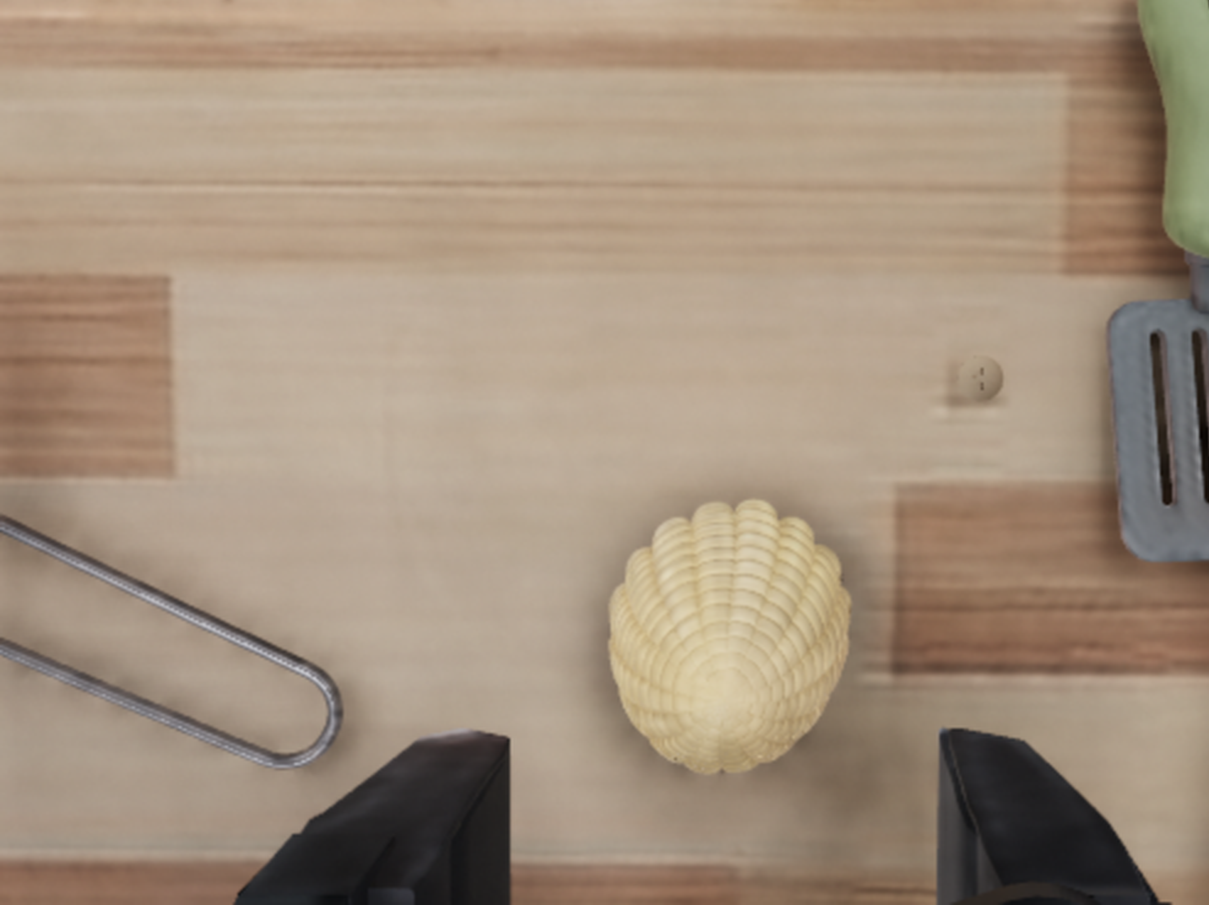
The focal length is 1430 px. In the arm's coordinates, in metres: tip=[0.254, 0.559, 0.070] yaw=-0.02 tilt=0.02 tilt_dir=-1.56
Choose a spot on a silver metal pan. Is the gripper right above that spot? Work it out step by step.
Silver metal pan: at (133, 589)
Spot straight below the gripper: (728, 770)
Error right in the image ~ -0.090 m
Error up in the image ~ 0.018 m
Image right, in the arm's axes = (cos(yaw), sin(yaw)) = (cos(-0.02), sin(-0.02)) = (1.000, -0.020)
Image up, in the arm's axes = (-sin(yaw), cos(yaw)) = (0.020, 1.000)
Move = error right * image right + error up * image up = -0.090 * (1.000, -0.020) + 0.018 * (0.020, 1.000) = (-0.090, 0.020) m
Goal = tip + move = (0.254, 0.559) + (-0.090, 0.020) = (0.164, 0.579) m
Distance to move = sqrt((-0.090)**2 + 0.020**2) = 0.092 m
Lined up (within 0.02 m)? 0.092 >= 0.02, so no
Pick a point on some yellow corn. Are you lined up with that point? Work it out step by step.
Yellow corn: at (751, 624)
Spot straight below the gripper: (728, 770)
Error right in the image ~ 0.004 m
Error up in the image ~ 0.022 m
Image right, in the arm's axes = (cos(yaw), sin(yaw)) = (cos(-0.02), sin(-0.02)) = (1.000, -0.020)
Image up, in the arm's axes = (-sin(yaw), cos(yaw)) = (0.020, 1.000)
Move = error right * image right + error up * image up = 0.004 * (1.000, -0.020) + 0.022 * (0.020, 1.000) = (0.004, 0.022) m
Goal = tip + move = (0.254, 0.559) + (0.004, 0.022) = (0.258, 0.581) m
Distance to move = sqrt(0.004**2 + 0.022**2) = 0.022 m
Lined up (within 0.02 m)? 0.022 >= 0.02, so no
